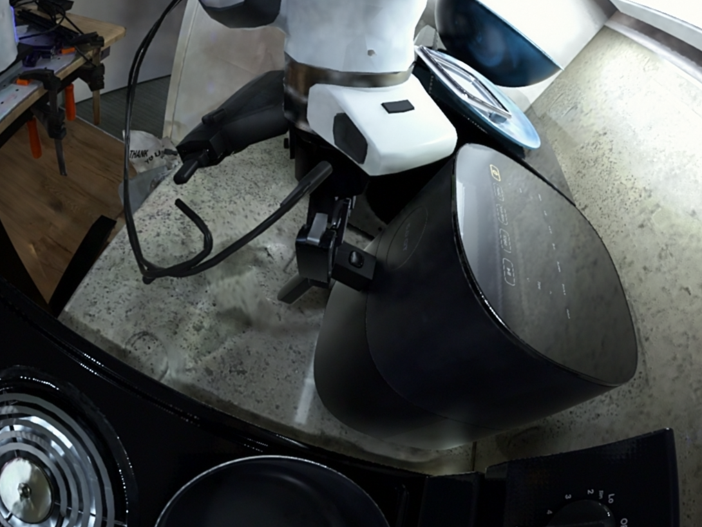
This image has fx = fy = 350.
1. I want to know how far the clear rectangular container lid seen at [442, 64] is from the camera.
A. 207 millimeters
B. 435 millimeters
B
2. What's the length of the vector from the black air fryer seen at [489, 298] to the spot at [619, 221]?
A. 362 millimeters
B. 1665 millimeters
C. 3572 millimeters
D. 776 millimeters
A
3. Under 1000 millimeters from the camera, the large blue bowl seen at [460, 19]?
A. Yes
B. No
A
